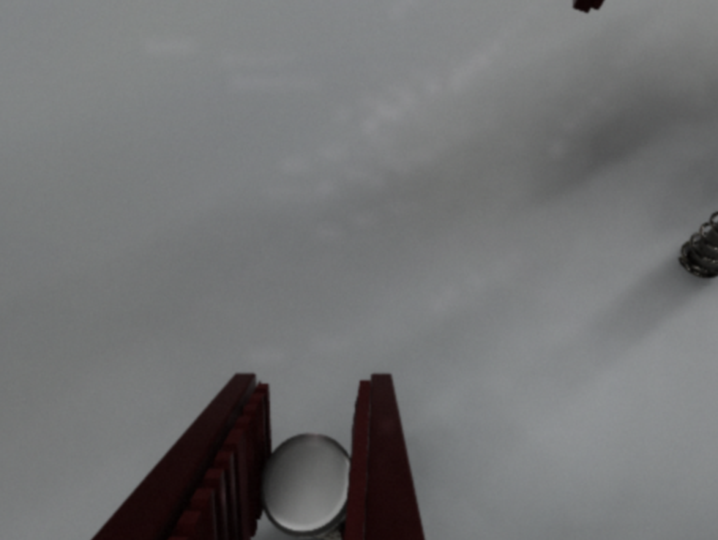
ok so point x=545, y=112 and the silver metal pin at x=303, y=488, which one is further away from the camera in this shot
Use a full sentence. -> Between point x=545, y=112 and the silver metal pin at x=303, y=488, the more distant from the lens is point x=545, y=112.
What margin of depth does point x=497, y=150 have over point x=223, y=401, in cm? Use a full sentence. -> Point x=497, y=150 is more remote from the camera than point x=223, y=401 by 12.9 centimeters.
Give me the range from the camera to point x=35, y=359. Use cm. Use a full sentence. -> Relative to the camera, point x=35, y=359 sits at a depth of 16.7 centimeters.
